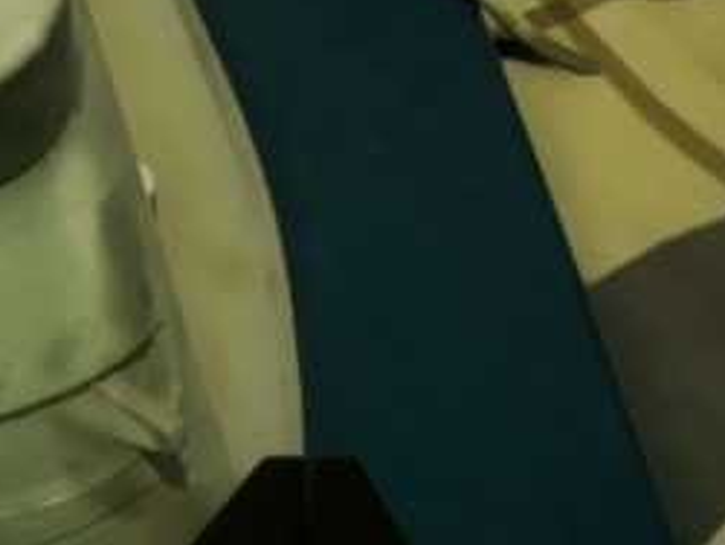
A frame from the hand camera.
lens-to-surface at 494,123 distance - 9.4 inches
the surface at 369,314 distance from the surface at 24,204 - 5.0 inches
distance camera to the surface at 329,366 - 7.8 inches
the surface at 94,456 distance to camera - 3.6 inches
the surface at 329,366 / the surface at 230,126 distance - 2.1 inches
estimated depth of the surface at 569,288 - 8.7 inches
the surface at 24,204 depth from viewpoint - 3.3 inches
